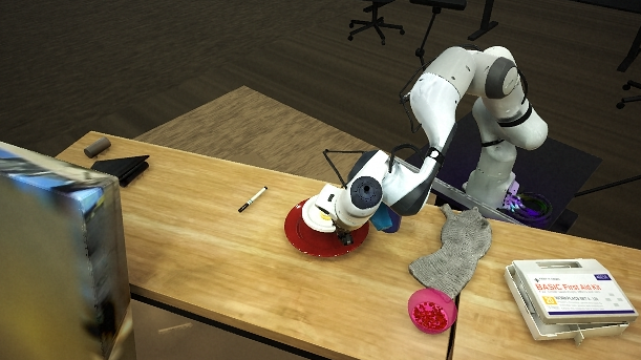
(1) which one is more distant the point at (8, 170) or the grey knitted cloth at (457, 258)
Solution: the grey knitted cloth at (457, 258)
(2) The small cylinder at (101, 148) — depth? Roughly is fine. Write numbers in words.
Solution: one hundred sixty-seven centimetres
(3) What's the camera's distance to the pink bowl at (429, 297)? Roughly is fine. Write numbers in words.
Solution: one hundred thirteen centimetres
(4) Estimate how far from the lens the point at (327, 291) is. Roughly is fine. Write numbers in words.
Solution: one hundred seventeen centimetres
(5) The point at (279, 235) vs the point at (486, 57): is the first one nearer the camera?
Solution: no
(6) Can you tell how far the point at (274, 246) is from the camera? Roughly is fine. Write numbers in words.
Solution: one hundred thirty centimetres
